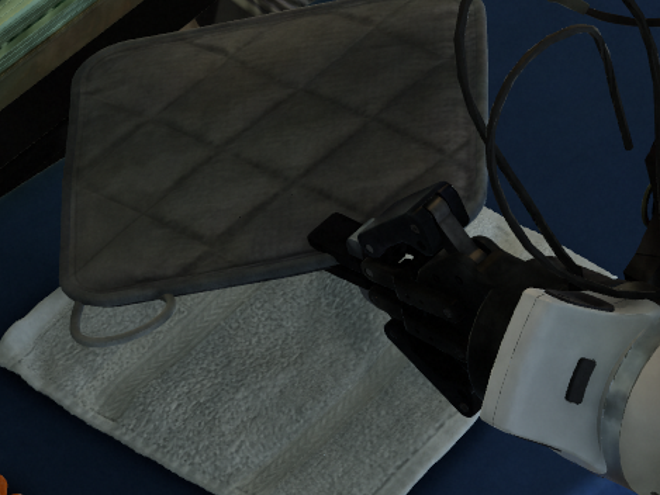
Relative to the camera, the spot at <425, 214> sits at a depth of 8.5 feet.
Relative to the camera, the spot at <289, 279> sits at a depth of 9.5 feet.
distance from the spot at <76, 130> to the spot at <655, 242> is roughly 1.2 feet
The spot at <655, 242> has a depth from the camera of 8.5 feet.
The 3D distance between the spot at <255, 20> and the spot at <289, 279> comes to 0.5 feet.
